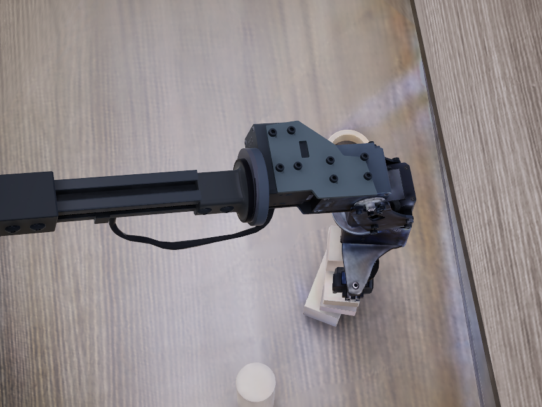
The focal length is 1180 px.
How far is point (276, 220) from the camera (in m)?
1.014
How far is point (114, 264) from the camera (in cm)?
99.4
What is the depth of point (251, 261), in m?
1.002
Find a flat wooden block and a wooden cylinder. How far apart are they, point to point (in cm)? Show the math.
Flat wooden block: pixel (332, 309), depth ≈ 95.1 cm
Wooden cylinder: pixel (260, 381), depth ≈ 87.8 cm
Offset in the image plane ≈ 7.1 cm
Depth offset = 95.1 − 87.8 = 7.3 cm
Distance = √(offset in the image plane² + depth offset²) = √(7.1² + 7.3²) = 10.2 cm
